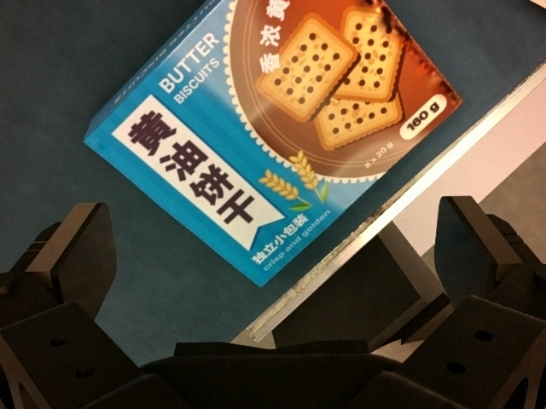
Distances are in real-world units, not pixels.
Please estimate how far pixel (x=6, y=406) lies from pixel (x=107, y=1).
26.1 cm.

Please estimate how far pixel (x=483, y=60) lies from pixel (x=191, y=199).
20.4 cm.

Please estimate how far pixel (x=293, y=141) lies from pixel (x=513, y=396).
24.2 cm.

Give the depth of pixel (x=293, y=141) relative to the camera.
32.1 cm.

